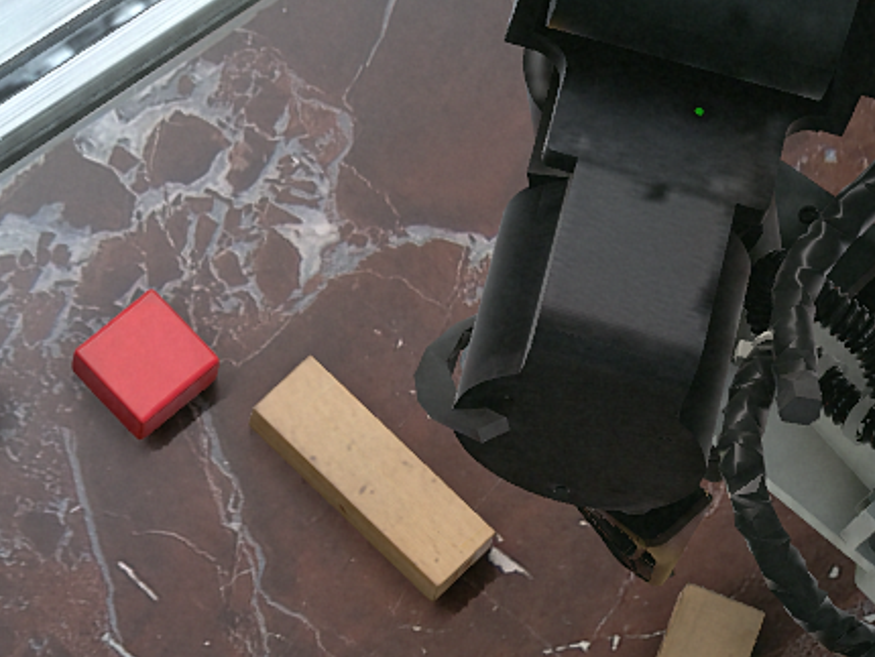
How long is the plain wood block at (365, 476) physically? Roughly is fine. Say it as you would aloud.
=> Eight centimetres.
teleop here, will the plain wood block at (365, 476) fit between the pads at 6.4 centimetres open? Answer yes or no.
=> Yes.
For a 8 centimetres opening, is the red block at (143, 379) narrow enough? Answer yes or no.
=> Yes.
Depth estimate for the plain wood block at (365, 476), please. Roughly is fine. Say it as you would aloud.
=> One hundred thirty-nine centimetres.
